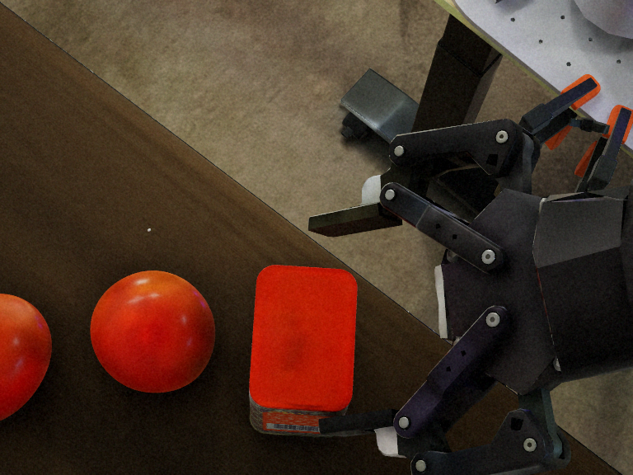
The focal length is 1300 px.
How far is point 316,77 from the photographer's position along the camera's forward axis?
219.9 cm

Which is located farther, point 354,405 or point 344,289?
point 354,405

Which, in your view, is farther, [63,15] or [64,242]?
[63,15]

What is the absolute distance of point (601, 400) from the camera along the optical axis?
2.058 m

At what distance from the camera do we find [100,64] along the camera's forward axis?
2.205 m

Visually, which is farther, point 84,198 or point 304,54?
point 304,54

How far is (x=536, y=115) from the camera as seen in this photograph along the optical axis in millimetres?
1398

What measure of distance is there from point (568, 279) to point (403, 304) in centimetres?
162.1

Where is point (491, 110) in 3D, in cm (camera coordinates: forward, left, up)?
(218.4, -29.5, 21.4)

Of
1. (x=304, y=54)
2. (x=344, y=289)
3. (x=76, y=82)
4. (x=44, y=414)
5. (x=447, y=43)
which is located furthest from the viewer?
(x=304, y=54)

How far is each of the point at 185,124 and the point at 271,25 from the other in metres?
0.228

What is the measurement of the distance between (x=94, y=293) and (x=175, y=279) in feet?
0.198

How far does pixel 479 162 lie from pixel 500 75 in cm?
170.5

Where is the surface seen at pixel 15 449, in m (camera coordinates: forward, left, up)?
(0.621, 0.144, -0.101)

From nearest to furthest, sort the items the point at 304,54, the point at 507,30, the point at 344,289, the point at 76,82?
the point at 344,289, the point at 76,82, the point at 507,30, the point at 304,54

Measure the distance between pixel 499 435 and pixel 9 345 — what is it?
0.223 meters

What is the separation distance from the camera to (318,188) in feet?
7.047

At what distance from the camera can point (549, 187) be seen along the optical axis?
214.9 centimetres

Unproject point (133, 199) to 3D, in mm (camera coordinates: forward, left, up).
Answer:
(659, 93, 19)

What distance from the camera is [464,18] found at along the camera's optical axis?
4.857 ft

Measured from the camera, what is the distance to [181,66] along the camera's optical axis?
2.204 metres

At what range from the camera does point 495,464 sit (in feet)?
1.652

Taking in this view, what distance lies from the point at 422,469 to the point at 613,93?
1003 millimetres
